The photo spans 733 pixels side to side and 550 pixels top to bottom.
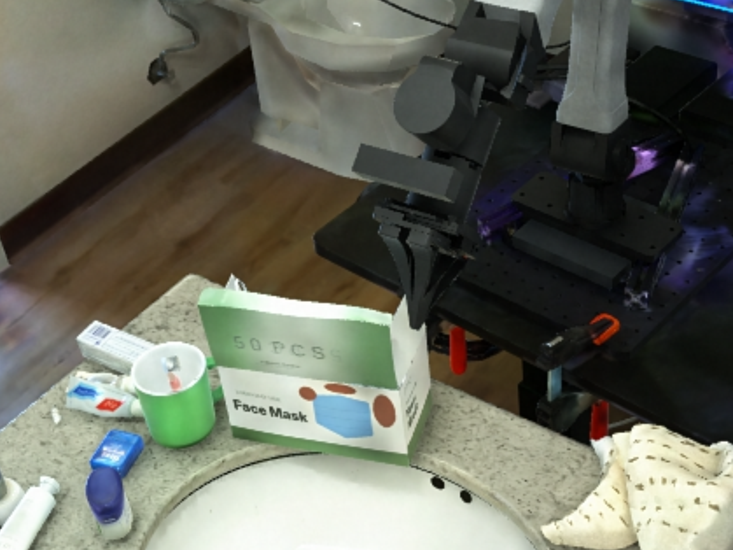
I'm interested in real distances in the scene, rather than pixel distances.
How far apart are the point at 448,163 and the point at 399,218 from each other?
6.7 cm

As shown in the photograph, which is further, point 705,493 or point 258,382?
point 258,382

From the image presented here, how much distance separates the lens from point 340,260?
5.438 feet

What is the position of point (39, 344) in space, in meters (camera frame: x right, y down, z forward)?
(-0.702, 0.148, 2.813)

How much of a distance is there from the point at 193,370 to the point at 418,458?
0.822 ft

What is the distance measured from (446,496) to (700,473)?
0.863 ft

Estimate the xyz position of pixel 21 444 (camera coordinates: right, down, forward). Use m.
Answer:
(-0.365, 0.179, 1.384)

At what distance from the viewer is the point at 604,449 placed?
1286 millimetres

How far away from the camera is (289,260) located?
2.954 meters

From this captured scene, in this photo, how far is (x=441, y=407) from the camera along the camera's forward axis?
4.498ft

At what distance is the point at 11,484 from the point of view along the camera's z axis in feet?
4.289

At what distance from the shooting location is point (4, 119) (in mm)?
2896

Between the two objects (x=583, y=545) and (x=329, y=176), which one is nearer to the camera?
(x=583, y=545)

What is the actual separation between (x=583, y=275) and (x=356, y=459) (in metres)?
0.367

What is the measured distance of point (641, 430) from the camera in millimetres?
1261

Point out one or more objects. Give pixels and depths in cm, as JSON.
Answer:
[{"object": "cream towel", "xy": [670, 484], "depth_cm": 119.3}, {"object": "face mask box", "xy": [300, 403], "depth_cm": 129.1}]

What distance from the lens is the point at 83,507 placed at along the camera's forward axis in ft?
4.293
